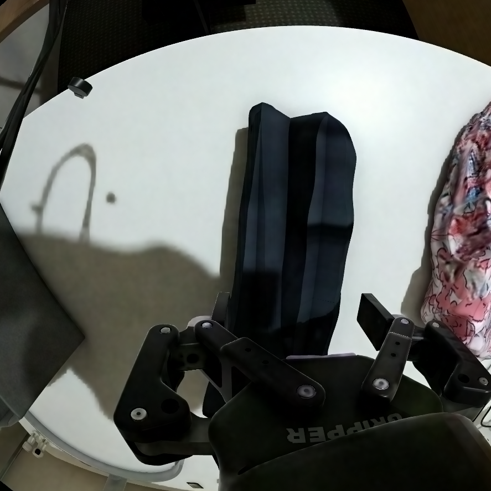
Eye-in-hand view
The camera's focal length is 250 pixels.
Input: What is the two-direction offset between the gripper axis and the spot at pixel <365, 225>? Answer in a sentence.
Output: Getting the TCP in line with the spot at pixel <365, 225> takes 6.5cm right and 4.6cm up.
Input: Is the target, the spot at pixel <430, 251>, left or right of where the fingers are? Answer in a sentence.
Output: In the photo, the spot at pixel <430, 251> is found to the right of the gripper.
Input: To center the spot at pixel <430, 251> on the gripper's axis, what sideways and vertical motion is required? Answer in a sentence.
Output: In the gripper's frame, pointing the fingers straight at the spot at pixel <430, 251> calls for a shift of 14.2cm right and 2.6cm up.
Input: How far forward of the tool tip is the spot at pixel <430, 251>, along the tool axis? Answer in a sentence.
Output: Moving straight along its axis, the tool tip reaches the level of the spot at pixel <430, 251> after 3.9cm.
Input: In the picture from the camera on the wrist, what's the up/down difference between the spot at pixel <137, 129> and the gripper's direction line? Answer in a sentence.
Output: In the end effector frame, the vertical misalignment between the approach axis and the spot at pixel <137, 129> is 12.9cm up.
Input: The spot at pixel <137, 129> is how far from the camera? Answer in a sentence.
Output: The camera is separated from the spot at pixel <137, 129> by 16.9cm.
